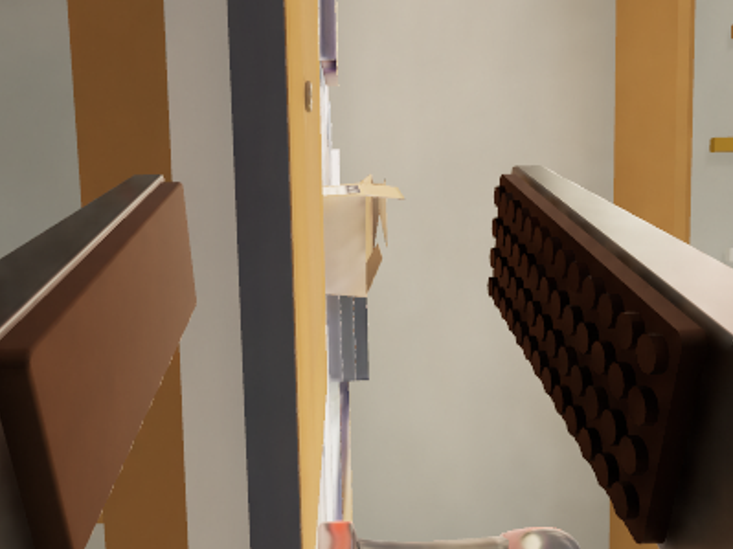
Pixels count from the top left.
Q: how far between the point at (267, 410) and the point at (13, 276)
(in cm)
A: 8.3
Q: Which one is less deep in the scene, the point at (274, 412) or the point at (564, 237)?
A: point at (564, 237)
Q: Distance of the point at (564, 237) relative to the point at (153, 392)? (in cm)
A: 5.1
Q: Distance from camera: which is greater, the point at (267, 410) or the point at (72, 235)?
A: point at (267, 410)
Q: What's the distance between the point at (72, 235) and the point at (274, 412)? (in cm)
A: 7.5
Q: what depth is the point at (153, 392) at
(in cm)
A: 7.6
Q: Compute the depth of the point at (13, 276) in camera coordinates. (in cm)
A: 5.6
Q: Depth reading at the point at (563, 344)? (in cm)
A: 7.1
